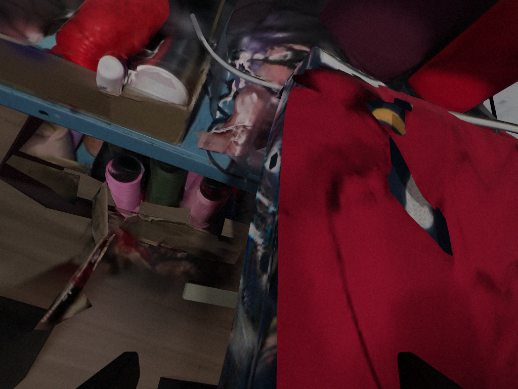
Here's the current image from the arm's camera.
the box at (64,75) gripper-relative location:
15.5 centimetres left / 12.5 centimetres up / 14.5 centimetres forward
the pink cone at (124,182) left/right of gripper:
Left
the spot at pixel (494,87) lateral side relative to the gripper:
Right
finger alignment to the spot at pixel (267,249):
0.0 centimetres right / 3.7 centimetres up
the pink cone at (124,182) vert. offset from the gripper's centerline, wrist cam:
0.9 centimetres up
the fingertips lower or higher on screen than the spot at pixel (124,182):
Lower
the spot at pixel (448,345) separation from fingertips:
6.9 centimetres
